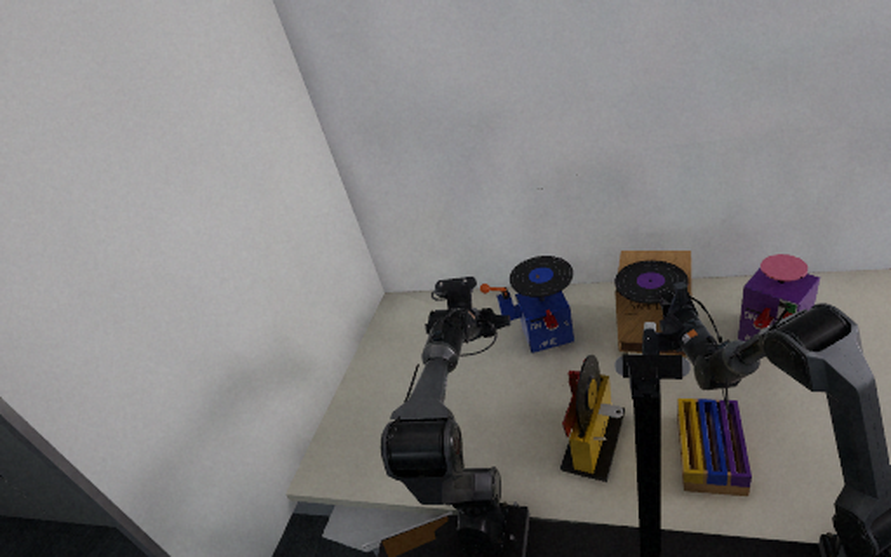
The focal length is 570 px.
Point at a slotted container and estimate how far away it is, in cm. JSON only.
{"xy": [712, 449], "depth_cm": 110.0}
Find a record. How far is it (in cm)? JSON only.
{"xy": [627, 284], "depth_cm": 123.6}
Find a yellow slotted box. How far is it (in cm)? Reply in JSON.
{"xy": [602, 429], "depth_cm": 115.7}
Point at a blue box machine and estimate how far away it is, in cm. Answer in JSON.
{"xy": [545, 326], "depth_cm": 136.5}
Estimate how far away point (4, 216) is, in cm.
71.8
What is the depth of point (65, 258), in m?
0.792
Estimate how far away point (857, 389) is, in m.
0.706
